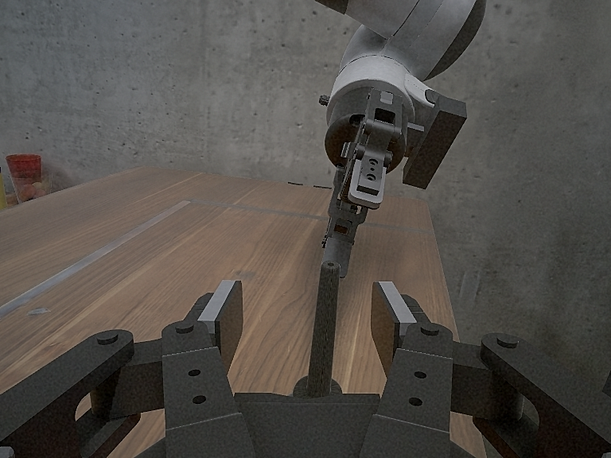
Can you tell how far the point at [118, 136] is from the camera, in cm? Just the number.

106.7

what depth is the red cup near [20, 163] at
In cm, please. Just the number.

104.6

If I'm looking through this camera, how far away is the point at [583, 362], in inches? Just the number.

39.3

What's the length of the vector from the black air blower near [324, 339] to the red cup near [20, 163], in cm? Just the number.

119.7

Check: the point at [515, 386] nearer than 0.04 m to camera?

no

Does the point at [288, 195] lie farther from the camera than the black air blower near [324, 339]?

yes

